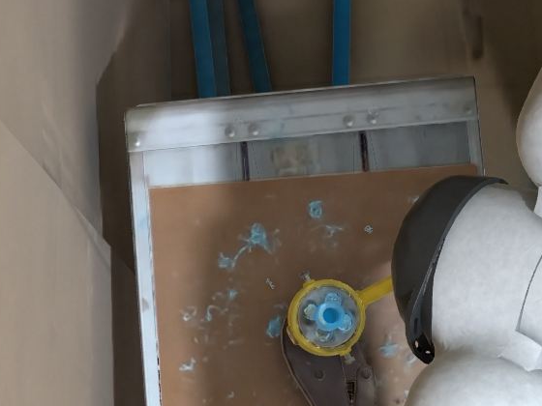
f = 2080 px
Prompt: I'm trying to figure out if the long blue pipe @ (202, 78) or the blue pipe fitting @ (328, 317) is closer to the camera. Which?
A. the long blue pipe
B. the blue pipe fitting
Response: B

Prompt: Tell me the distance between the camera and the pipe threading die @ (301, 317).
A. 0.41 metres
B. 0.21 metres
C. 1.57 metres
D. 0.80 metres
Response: C

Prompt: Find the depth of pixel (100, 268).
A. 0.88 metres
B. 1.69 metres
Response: B

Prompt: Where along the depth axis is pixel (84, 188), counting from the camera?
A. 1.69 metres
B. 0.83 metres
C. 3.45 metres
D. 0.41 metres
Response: A

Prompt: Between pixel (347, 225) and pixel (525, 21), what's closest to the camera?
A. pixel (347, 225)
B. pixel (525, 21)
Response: A

